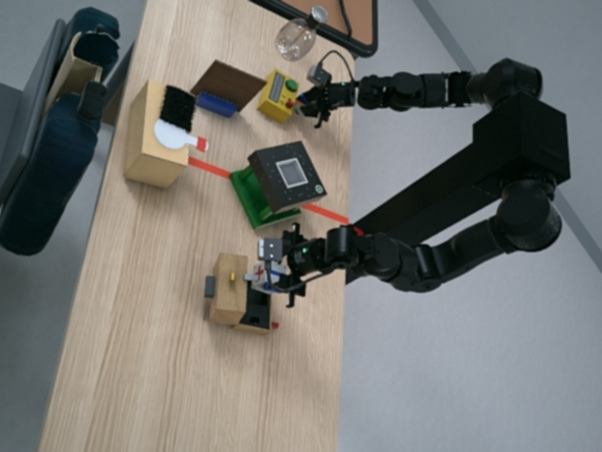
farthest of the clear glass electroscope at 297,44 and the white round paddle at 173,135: the clear glass electroscope
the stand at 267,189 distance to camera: 1.41 meters
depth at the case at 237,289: 1.29 meters
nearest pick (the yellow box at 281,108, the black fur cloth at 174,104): the black fur cloth
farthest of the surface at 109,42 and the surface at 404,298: the surface at 404,298
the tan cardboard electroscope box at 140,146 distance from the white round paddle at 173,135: 0.07 meters
